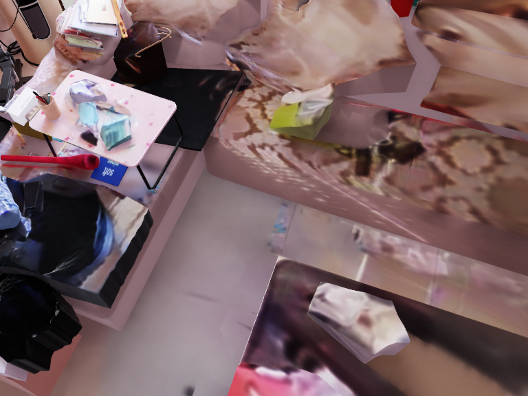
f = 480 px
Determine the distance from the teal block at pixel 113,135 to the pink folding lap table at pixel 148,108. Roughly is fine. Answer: 0.2 m
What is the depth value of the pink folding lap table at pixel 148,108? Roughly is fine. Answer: 2.2 m
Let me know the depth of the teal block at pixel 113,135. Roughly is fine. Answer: 2.1 m
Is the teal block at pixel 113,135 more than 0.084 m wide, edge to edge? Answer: yes
